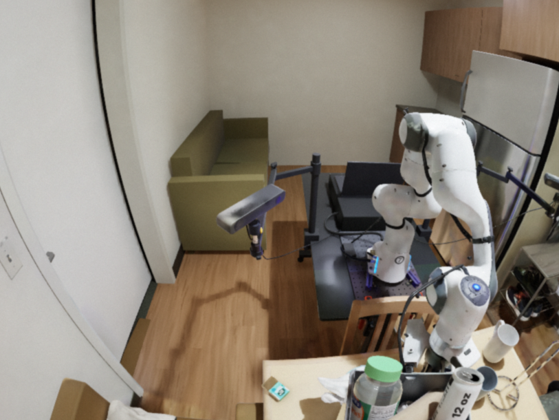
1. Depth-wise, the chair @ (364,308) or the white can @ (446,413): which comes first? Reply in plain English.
the white can
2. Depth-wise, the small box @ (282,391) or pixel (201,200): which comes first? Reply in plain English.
the small box @ (282,391)
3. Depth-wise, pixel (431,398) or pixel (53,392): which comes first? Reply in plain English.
pixel (431,398)
